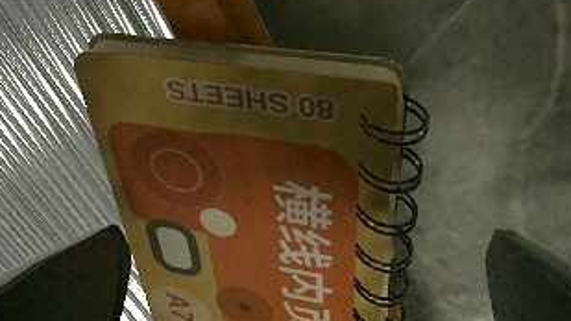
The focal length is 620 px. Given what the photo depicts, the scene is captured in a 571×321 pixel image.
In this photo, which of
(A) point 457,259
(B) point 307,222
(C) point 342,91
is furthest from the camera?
(A) point 457,259

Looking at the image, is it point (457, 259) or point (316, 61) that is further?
point (457, 259)

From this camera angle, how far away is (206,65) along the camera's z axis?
0.122 meters

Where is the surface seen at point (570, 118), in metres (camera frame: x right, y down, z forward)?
(0.064, -0.009, 0.135)

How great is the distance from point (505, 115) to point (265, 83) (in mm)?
59

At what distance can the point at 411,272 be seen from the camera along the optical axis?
0.186 m

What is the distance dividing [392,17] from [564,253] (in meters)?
0.079

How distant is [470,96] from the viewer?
14.2 cm

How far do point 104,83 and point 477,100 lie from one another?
0.273 ft

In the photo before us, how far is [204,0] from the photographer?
0.125 metres

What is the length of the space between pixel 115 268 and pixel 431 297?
0.097 meters

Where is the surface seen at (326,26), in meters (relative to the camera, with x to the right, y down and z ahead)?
(0.010, -0.032, 0.147)

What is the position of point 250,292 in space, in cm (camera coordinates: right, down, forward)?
(-0.9, 3.5, 16.4)

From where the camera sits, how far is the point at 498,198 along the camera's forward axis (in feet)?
0.513

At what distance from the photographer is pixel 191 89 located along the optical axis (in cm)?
12.8

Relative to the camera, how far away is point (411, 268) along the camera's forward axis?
18.5cm

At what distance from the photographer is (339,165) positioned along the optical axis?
0.125 meters

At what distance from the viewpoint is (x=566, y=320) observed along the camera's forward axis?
0.096m

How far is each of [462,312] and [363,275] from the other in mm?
63

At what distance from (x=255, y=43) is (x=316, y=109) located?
0.022m

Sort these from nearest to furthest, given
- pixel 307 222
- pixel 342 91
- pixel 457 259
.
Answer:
pixel 342 91 → pixel 307 222 → pixel 457 259

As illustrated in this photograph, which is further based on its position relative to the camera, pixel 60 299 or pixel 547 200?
pixel 547 200

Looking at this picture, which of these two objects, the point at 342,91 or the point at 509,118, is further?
the point at 509,118
